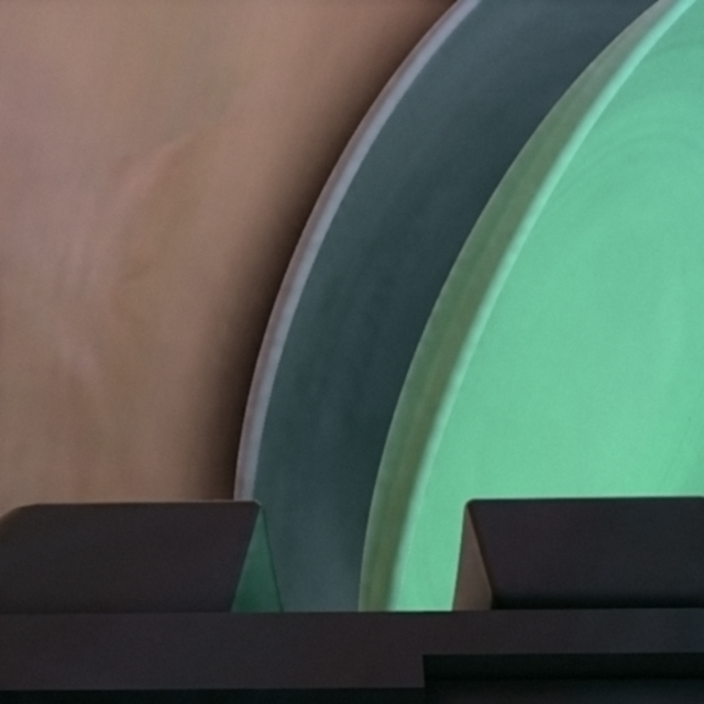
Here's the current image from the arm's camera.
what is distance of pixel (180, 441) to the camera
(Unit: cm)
Around 15.3 cm.
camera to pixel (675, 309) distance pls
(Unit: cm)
Its depth is about 25.6 cm.
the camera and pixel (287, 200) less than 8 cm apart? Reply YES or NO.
NO
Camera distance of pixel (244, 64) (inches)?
Approximately 5.3 in.
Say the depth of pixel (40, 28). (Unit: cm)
I'd estimate 11.0 cm.
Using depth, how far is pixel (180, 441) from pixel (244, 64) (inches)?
That's roughly 3.0 in.
